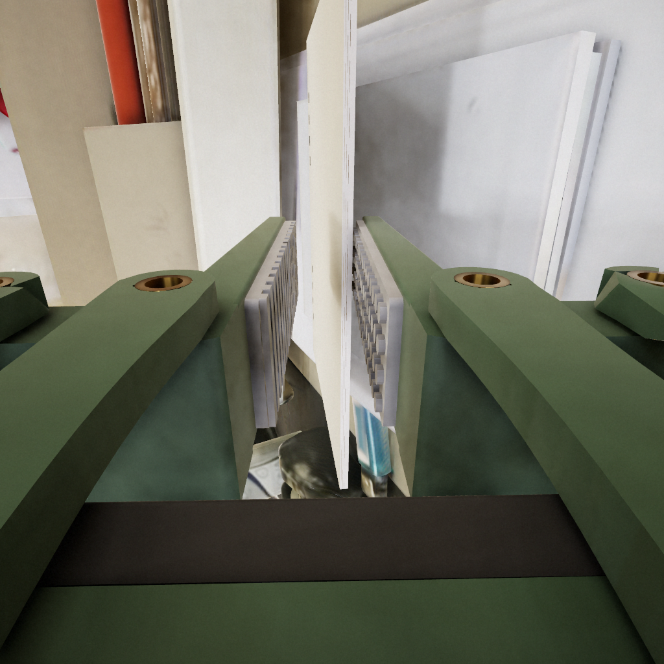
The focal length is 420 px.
farther one between the spot at (x=364, y=334) and the spot at (x=165, y=229) = spot at (x=165, y=229)
depth reading for the spot at (x=561, y=279) (inches) = 4.2
the spot at (x=249, y=453) observed depth (inches) = 2.4
closest to lens, the spot at (x=321, y=197) or the spot at (x=272, y=289) = spot at (x=272, y=289)
lens-to-spot at (x=320, y=649) distance (inches) = 0.7
